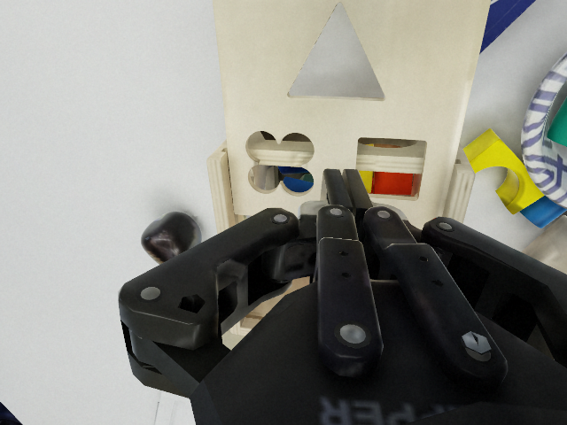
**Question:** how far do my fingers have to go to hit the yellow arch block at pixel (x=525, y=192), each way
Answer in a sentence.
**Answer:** I'd say 16.5 centimeters to the right, 6.0 centimeters down and 11.2 centimeters forward.

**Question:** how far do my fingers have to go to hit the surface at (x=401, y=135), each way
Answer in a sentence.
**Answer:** I'd say 3.6 centimeters to the right, 1.3 centimeters up and 3.5 centimeters forward.

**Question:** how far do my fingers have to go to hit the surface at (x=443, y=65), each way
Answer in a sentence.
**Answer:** I'd say 4.9 centimeters to the right, 4.7 centimeters up and 3.2 centimeters forward.

